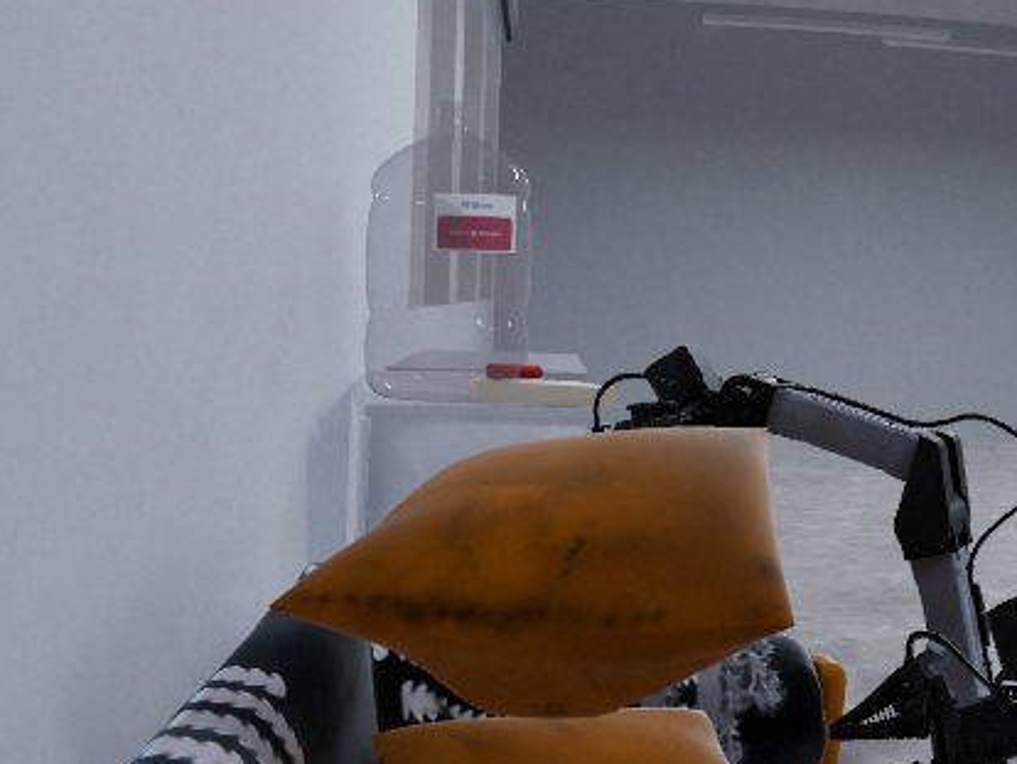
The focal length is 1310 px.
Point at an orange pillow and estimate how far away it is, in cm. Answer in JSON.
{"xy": [485, 593], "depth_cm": 94.6}
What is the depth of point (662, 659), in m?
0.919
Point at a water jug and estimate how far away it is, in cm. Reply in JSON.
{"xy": [445, 315], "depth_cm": 202.3}
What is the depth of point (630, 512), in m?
1.016
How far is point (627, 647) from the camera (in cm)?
91.1
